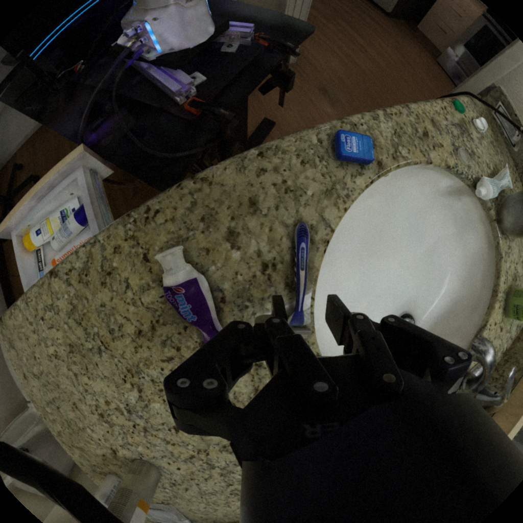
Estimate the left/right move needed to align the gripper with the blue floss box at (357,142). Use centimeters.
right: 8.8
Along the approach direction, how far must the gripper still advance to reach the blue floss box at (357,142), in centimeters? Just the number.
12.0
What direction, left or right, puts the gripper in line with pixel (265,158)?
left
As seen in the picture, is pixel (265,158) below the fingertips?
no
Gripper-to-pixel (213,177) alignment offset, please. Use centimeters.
left: 8.5, up: 10.5
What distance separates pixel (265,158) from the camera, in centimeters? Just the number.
25.8
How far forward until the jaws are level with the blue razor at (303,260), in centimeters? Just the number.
8.1
